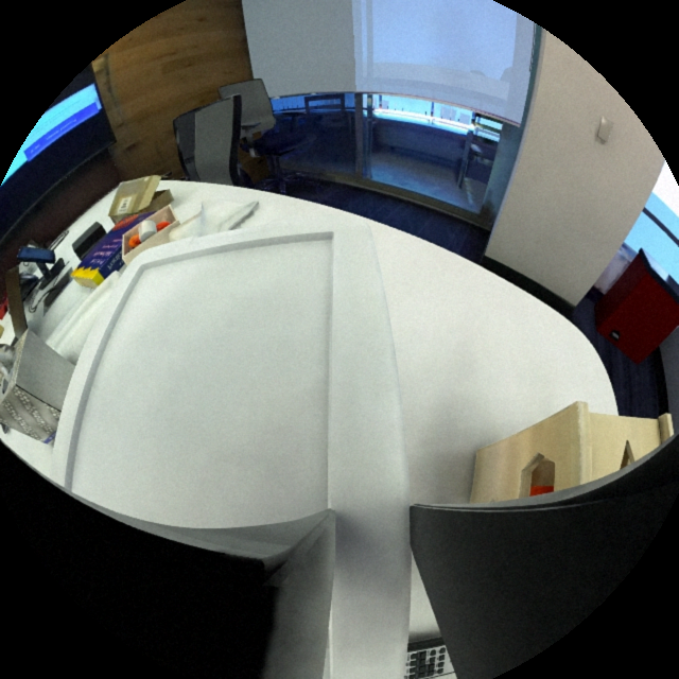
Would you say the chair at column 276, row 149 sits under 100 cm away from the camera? No
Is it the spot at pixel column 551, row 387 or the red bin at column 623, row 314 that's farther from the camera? red bin at column 623, row 314
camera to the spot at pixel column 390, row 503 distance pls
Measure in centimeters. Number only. 6.9
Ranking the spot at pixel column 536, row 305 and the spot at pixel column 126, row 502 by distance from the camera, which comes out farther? spot at pixel column 536, row 305
